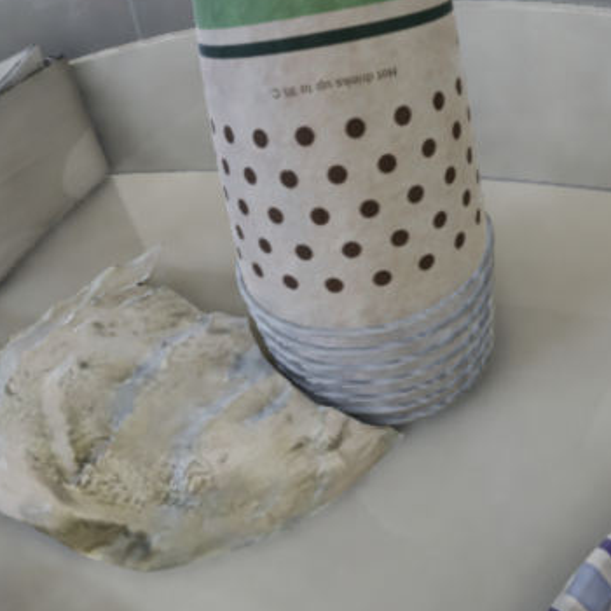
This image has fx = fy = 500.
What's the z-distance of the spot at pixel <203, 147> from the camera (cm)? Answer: 33.9
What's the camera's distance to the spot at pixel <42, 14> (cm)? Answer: 33.3
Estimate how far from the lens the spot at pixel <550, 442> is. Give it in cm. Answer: 14.5
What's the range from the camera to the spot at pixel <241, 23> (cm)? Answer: 9.3
